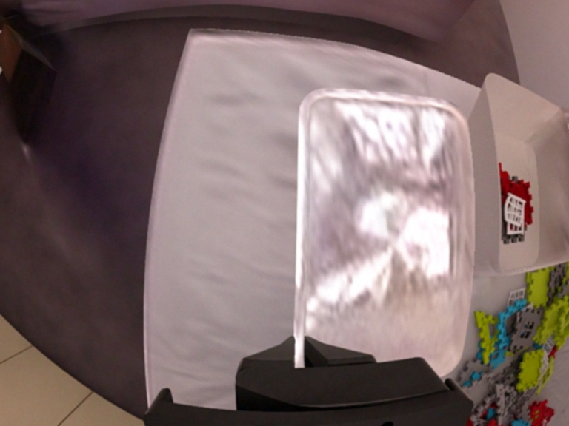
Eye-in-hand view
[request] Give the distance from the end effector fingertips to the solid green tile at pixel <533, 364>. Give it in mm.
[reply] That's about 343 mm.
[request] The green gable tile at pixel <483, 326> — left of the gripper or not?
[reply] No.
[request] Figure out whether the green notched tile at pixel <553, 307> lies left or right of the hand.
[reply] The green notched tile at pixel <553, 307>? right.
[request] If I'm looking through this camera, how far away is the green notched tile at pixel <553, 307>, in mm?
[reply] The green notched tile at pixel <553, 307> sits about 227 mm away.
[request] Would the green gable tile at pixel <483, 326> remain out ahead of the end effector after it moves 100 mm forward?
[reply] No.
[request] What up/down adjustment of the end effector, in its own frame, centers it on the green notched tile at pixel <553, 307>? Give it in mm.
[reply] The gripper's vertical error to the green notched tile at pixel <553, 307>, expressed in its own frame, is 39 mm down.
